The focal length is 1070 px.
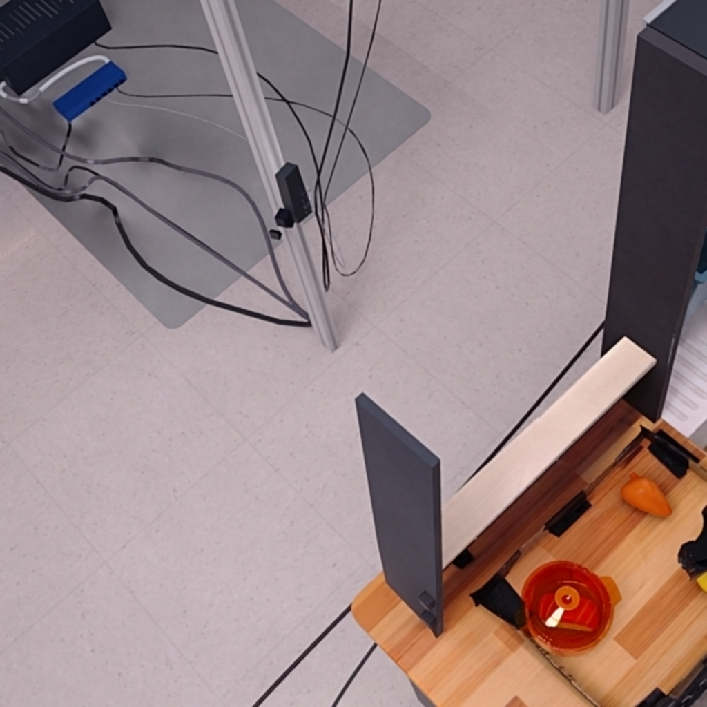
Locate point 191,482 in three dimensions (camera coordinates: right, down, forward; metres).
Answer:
(-0.273, 0.218, 1.805)

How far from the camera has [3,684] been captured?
168.1 cm

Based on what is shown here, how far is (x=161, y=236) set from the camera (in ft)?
6.787

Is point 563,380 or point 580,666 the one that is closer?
point 580,666

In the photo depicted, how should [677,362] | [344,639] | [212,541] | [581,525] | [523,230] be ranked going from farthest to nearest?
[523,230] > [212,541] > [344,639] > [677,362] > [581,525]

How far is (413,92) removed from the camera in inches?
84.98

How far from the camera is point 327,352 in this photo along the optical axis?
1.891 meters

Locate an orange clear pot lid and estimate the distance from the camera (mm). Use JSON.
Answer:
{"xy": [553, 605], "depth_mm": 1035}

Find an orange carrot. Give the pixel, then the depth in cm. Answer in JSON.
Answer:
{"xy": [638, 487], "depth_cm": 110.2}

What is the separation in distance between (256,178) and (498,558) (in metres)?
1.182

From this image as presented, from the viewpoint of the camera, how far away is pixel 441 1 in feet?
7.457

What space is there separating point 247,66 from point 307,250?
39.3cm

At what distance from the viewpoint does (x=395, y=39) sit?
2.238 m

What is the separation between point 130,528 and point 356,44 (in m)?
1.115

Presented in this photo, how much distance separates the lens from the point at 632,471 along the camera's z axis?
3.765 ft

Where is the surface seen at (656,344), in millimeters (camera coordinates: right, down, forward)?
(296, -9, 1045)

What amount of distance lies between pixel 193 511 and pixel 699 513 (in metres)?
0.917

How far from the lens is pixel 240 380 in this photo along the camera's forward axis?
1.888 m

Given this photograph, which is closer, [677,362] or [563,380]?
[677,362]
